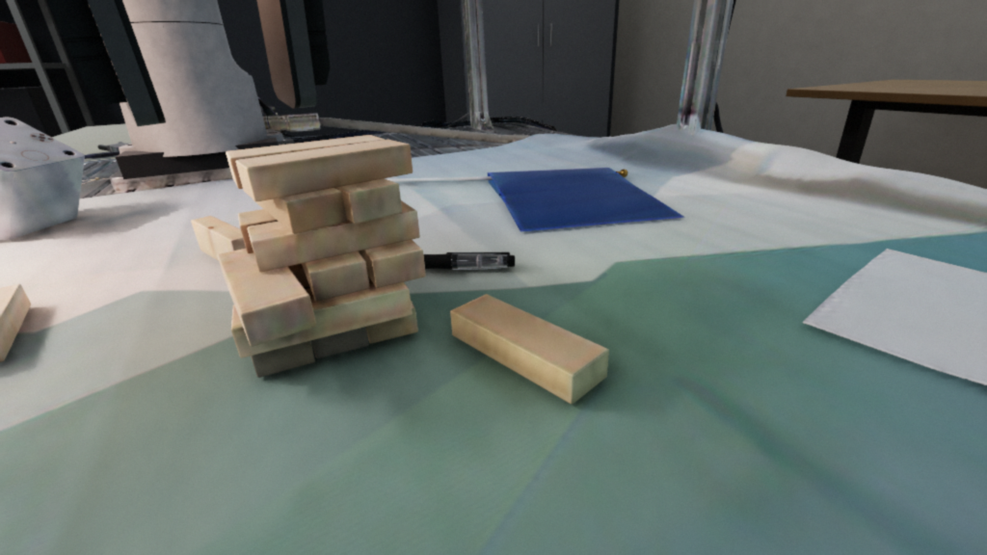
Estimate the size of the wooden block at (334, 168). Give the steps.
True size ~ 7.7 cm
Edges: (241, 181), (411, 158)
Size in pixels = sqrt((411 - 241)**2 + (181 - 158)**2) = 172 px
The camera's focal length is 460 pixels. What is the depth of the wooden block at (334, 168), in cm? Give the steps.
Distance = focal length * true size / size in pixels = 460 * 7.7 / 172 = 20.6 cm
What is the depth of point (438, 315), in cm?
25.3
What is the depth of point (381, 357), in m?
0.22
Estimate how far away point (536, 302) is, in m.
0.26
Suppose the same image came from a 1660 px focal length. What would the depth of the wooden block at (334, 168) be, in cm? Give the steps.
Distance = focal length * true size / size in pixels = 1660 * 7.7 / 172 = 74.3 cm
